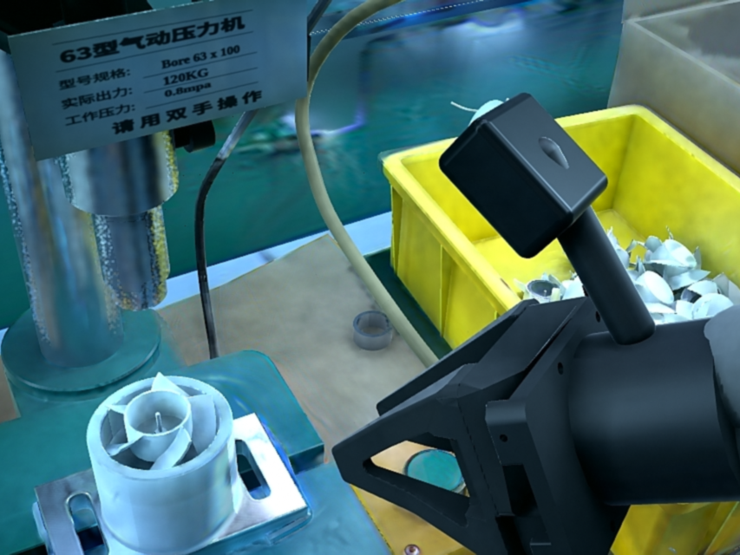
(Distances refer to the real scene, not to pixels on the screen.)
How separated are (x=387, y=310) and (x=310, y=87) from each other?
12.6 centimetres

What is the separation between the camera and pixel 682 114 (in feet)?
2.101

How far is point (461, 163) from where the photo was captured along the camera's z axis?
0.283m

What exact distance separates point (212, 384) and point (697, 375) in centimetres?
27.0

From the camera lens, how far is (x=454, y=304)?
0.566 meters

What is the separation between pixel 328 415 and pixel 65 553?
0.177 meters

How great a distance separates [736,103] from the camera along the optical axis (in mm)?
591

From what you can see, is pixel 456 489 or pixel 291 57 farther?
pixel 456 489

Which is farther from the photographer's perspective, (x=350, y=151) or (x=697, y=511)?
(x=350, y=151)

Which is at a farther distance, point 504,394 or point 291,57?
point 504,394

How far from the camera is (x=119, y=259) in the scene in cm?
31.6

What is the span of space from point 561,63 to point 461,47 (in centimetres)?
10.2

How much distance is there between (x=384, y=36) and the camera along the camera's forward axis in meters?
0.976

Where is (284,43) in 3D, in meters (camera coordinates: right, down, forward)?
(-0.021, -0.057, 0.235)

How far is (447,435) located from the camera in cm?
30.2

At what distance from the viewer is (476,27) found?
100.2 cm

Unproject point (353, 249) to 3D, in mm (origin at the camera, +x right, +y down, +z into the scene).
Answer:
(-8, -14, 472)
